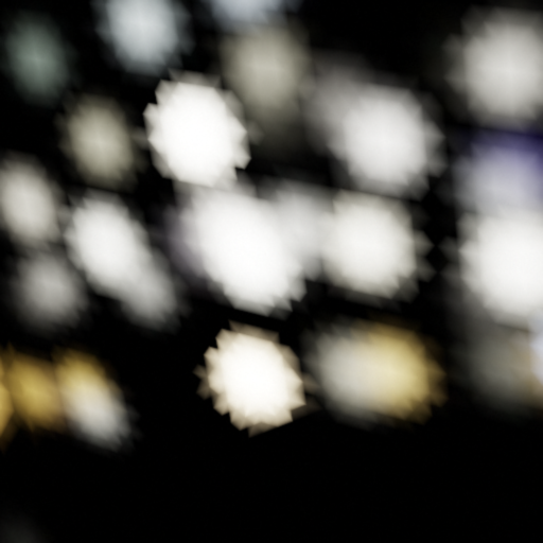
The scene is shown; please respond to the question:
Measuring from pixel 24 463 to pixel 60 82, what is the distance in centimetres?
76.8

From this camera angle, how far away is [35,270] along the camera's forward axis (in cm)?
80.3

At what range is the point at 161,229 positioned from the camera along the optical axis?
2.401ft

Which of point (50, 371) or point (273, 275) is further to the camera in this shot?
point (50, 371)

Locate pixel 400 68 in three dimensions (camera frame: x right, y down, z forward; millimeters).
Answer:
(185, -291, 607)

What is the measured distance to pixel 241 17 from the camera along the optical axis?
2.105ft

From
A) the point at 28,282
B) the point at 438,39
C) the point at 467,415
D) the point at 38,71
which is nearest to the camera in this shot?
the point at 438,39

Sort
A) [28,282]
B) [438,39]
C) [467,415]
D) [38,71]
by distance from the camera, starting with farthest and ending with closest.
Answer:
[28,282] → [38,71] → [467,415] → [438,39]

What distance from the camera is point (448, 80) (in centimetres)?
59.7

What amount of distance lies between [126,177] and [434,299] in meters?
0.55

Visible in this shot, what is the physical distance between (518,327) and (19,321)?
2.911 ft

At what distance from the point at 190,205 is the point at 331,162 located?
0.798 ft

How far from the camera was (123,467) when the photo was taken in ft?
2.76

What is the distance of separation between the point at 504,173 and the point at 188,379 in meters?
0.61

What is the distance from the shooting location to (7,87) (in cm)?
74.7

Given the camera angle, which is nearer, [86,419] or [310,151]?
[310,151]

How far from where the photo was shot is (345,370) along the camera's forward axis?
0.71m

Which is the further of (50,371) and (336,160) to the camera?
(50,371)

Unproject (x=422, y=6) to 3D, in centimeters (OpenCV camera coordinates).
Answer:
(21.0, -36.7, 58.8)

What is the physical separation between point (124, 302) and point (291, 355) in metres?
0.32

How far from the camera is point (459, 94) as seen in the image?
1.959 feet

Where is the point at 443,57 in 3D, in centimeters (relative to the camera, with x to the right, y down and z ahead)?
(24.1, -29.9, 59.3)

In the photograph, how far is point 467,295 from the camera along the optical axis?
64.3 centimetres
